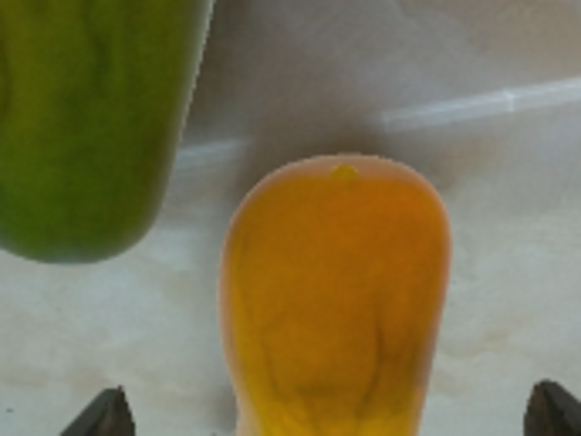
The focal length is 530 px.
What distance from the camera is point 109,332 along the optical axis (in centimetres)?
14.9

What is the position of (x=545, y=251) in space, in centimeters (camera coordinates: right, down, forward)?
(6.0, 0.7, 12.8)

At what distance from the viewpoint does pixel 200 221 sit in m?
0.125

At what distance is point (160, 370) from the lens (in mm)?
158

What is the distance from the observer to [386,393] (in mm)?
96

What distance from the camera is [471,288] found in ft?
0.444

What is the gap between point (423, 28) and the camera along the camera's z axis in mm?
97

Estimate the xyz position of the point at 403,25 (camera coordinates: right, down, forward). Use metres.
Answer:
(0.021, -0.037, 0.097)

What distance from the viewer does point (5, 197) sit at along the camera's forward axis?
0.077 m

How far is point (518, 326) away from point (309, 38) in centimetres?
9.4

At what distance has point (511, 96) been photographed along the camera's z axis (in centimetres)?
10.5
